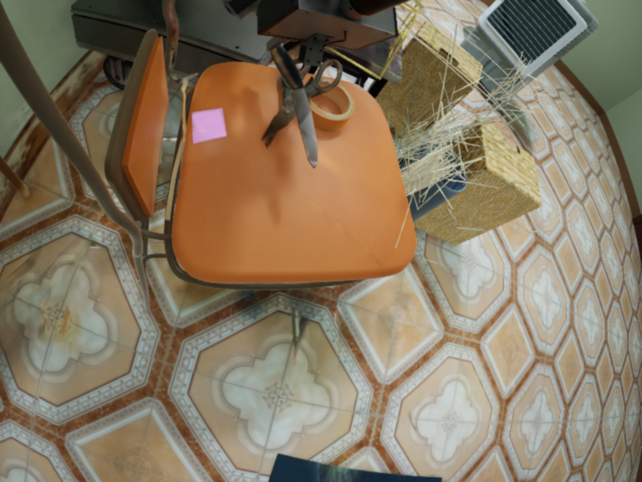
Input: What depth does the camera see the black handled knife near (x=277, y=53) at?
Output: Maybe 42.1 centimeters.
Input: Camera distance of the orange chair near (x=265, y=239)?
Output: Close to 41.2 centimeters.
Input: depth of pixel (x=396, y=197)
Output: 52.0 centimeters from the camera.
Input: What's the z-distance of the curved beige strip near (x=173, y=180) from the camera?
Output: 39.9 centimeters.
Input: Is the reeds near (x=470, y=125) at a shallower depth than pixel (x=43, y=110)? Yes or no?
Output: No.
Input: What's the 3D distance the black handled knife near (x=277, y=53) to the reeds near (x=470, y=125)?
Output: Just about 48.6 centimeters.
